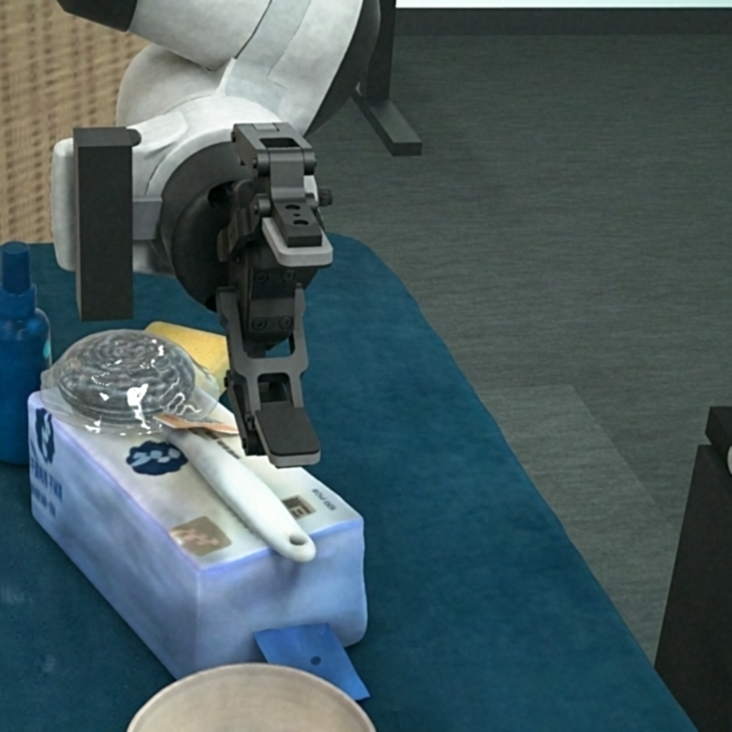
<question>Quick check: how far is the grey round dome at column 160, row 406 from the point at column 557, row 685? [m] Digits only.</question>
<answer>0.269</answer>
<question>What's farther from the viewpoint: the point at column 234, row 606 or the point at column 8, row 419?</question>
<answer>point at column 8, row 419</answer>
<question>How far back from the lens is the grey round dome at column 160, row 406? [m] Digits only.</question>
<answer>0.888</answer>
<question>Which one is deeper in the image, the point at column 260, row 480 or the point at column 723, row 567?</question>
<answer>point at column 723, row 567</answer>
<question>Please verify whether the lens is less than 1 m from the point at column 188, row 456. (Y/N)</question>
<answer>Y.</answer>
